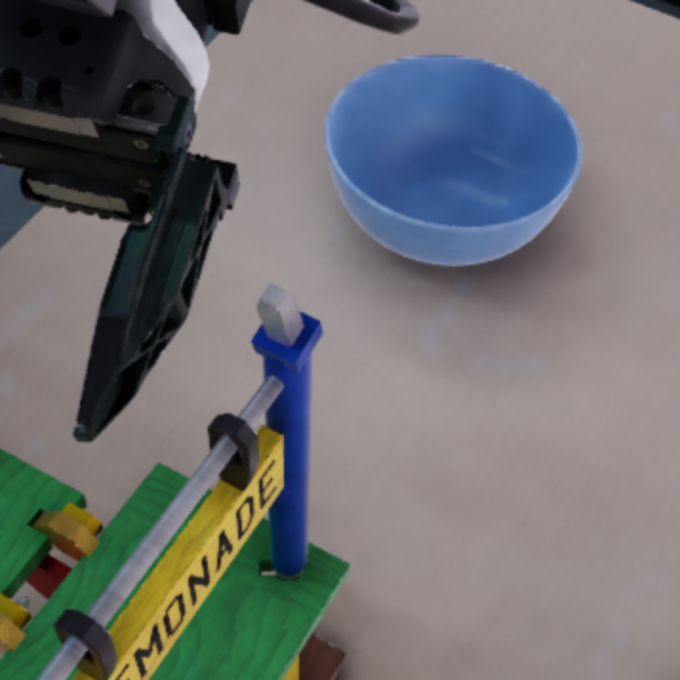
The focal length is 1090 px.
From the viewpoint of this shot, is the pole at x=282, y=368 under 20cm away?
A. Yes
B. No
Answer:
B.
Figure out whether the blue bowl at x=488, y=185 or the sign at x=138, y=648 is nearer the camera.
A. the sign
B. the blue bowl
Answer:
A.
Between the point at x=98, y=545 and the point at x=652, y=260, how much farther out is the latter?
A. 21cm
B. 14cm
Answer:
A.
